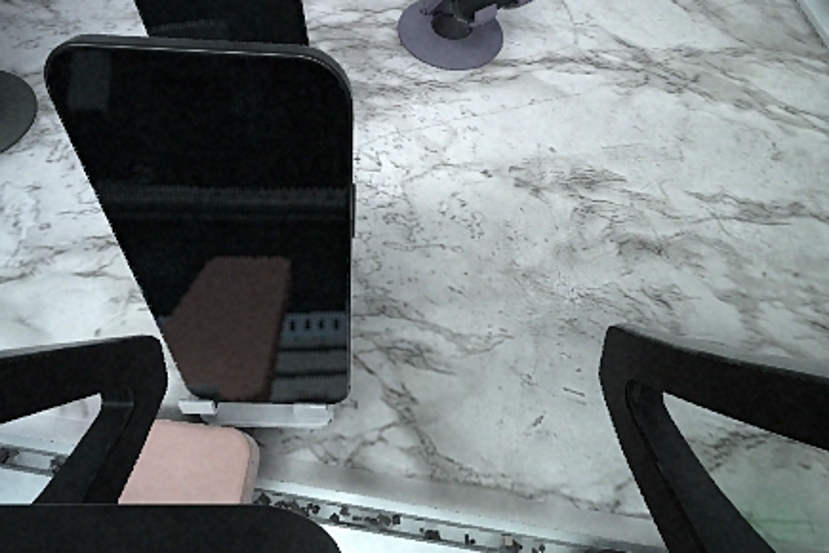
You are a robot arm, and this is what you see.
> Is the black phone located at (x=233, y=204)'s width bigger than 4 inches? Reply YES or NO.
NO
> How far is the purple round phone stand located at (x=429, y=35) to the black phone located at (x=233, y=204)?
about 11.5 inches
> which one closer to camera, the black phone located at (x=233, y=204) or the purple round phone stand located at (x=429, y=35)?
the black phone
